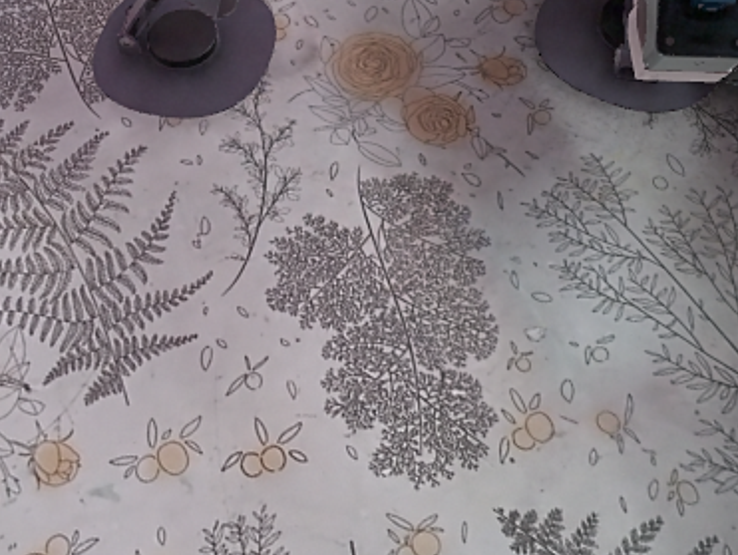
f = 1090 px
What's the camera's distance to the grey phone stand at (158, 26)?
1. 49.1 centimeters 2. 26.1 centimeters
1
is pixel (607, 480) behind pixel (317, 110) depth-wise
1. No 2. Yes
1
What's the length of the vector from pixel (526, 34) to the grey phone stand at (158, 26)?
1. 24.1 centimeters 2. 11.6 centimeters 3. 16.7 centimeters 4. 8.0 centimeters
3
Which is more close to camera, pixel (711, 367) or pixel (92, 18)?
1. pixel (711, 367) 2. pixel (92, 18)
1
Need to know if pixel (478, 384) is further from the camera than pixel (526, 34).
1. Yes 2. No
2
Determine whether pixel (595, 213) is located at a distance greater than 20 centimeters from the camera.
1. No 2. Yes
2
